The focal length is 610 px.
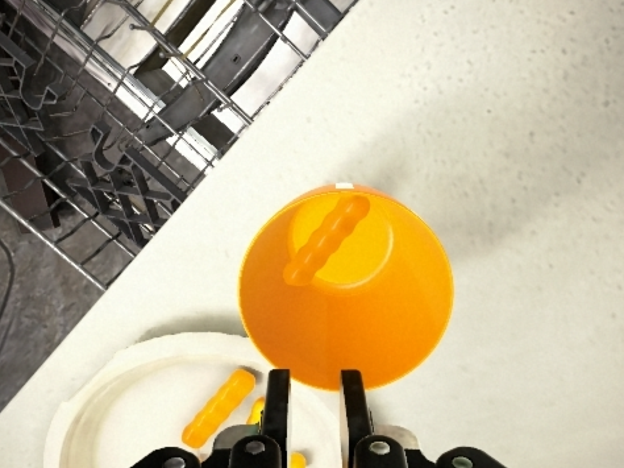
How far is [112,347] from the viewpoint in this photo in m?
0.315

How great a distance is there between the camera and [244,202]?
0.956ft

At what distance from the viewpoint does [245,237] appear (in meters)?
0.296

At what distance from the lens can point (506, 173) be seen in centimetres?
28.3

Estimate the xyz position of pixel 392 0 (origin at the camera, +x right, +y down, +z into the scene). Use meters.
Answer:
(0.035, -0.101, 0.264)

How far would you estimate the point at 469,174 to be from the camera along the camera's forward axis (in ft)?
0.930

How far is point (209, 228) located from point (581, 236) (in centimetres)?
17.8

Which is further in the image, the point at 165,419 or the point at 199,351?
the point at 165,419

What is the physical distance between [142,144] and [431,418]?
0.388 metres

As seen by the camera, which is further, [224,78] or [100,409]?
[224,78]

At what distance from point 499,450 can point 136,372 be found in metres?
0.195

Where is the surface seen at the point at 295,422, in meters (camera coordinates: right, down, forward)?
(-0.009, 0.100, 0.321)

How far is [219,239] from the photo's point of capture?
29.7 centimetres

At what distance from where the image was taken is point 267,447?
0.143m

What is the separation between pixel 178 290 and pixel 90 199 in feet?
0.723

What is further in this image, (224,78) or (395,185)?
(224,78)

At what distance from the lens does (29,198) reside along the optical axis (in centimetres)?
113.2

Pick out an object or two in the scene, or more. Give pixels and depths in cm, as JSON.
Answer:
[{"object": "toy fry", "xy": [233, 396], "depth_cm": 30.7}, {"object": "dishwasher rack", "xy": [208, 96], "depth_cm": 59.6}]
